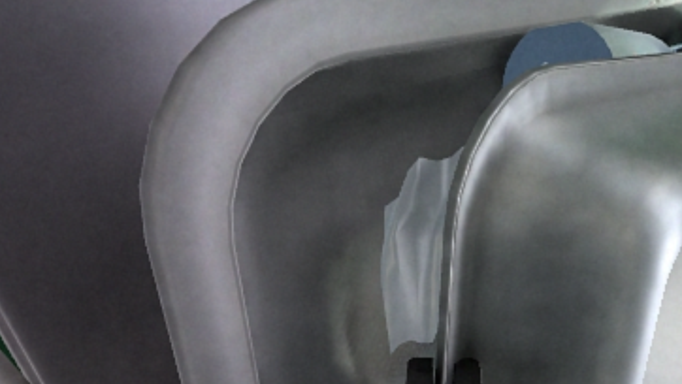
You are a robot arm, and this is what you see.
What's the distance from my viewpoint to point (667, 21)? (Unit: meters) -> About 0.242 meters from the camera.
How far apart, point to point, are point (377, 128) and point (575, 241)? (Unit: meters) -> Roughly 0.078 meters.
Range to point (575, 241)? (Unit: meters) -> Maybe 0.130 meters.
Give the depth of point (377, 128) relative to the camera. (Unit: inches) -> Approximately 7.2 inches.
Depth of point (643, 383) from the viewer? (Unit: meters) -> It's 0.138 meters away.
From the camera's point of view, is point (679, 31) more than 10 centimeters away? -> yes
